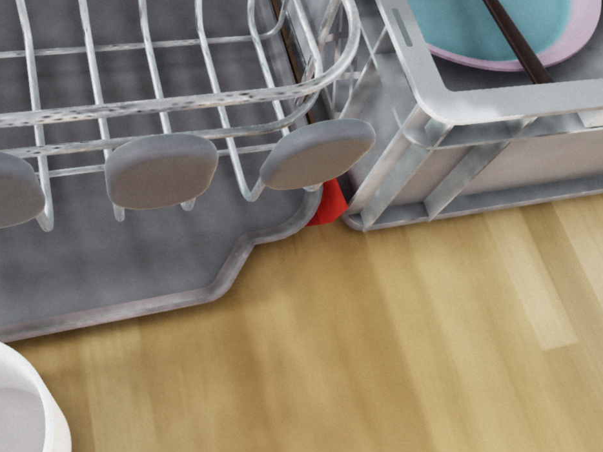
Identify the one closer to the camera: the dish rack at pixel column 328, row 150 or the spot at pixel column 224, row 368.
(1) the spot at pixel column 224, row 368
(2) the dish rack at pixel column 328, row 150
2
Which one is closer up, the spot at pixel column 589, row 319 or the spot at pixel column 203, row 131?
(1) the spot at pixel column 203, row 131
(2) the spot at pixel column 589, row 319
1
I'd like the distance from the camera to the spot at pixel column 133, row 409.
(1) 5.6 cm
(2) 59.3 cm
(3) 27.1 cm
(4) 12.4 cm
3
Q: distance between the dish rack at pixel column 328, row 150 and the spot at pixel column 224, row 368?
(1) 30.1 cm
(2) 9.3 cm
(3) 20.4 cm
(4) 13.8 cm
4
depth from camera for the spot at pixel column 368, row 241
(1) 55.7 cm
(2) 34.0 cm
2
